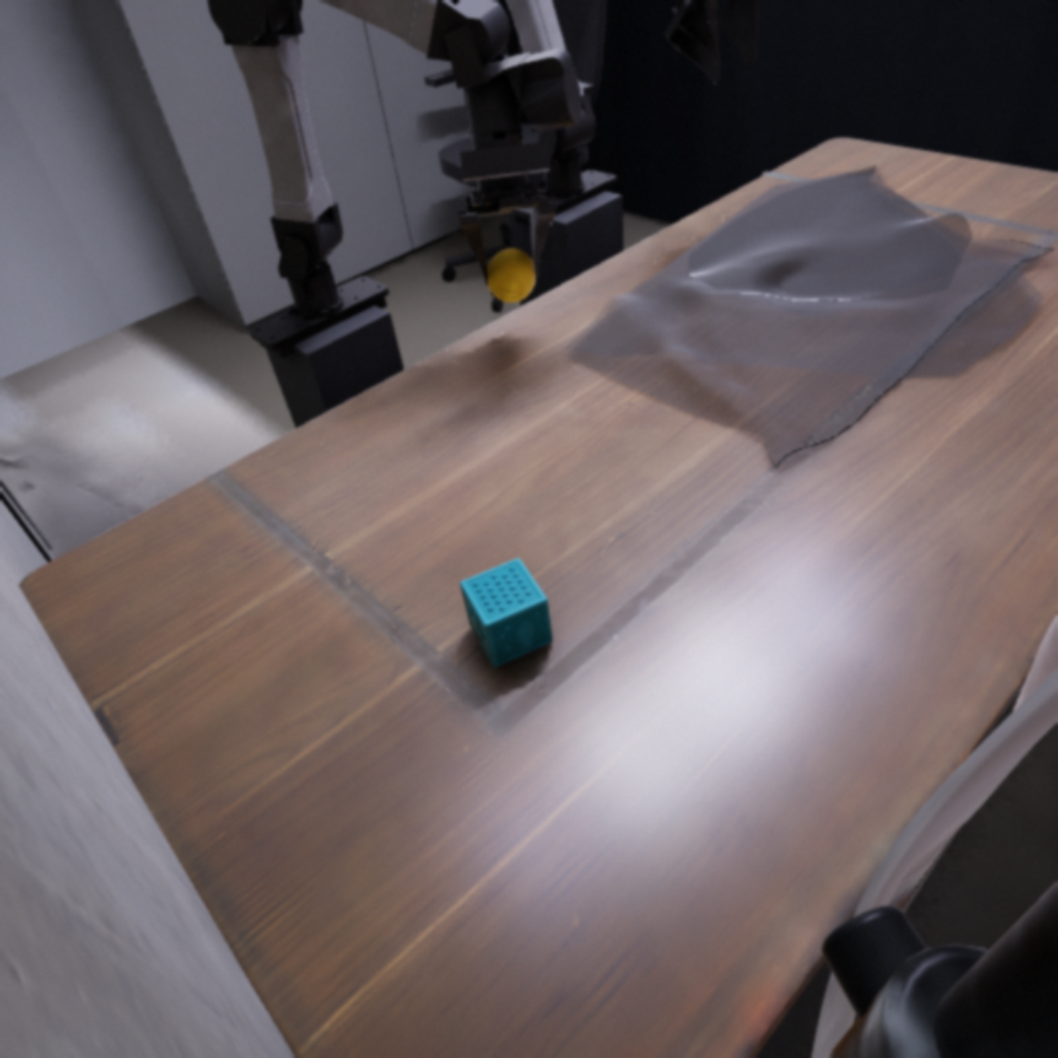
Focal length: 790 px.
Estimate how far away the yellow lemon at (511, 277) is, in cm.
91.9
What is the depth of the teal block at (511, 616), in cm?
64.4
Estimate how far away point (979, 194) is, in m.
1.190
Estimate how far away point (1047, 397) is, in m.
0.813
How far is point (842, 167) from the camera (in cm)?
132.6
